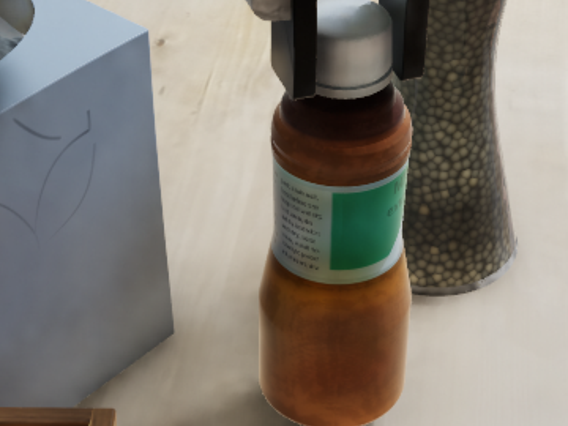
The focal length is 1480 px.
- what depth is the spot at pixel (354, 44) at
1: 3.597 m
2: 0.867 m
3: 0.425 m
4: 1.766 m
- 3
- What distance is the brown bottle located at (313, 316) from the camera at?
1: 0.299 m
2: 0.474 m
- 2
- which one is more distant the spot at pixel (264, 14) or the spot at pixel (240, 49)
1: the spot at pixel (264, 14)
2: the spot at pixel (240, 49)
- 2
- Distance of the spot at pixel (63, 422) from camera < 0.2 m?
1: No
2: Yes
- 1
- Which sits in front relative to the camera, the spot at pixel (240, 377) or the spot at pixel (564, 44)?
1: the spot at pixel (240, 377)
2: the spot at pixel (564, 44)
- 1
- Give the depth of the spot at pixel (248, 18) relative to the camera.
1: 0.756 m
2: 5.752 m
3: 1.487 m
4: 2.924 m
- 1
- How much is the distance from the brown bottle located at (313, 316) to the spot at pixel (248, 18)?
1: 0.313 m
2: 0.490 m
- 1
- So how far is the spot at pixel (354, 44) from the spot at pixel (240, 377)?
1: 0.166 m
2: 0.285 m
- 1
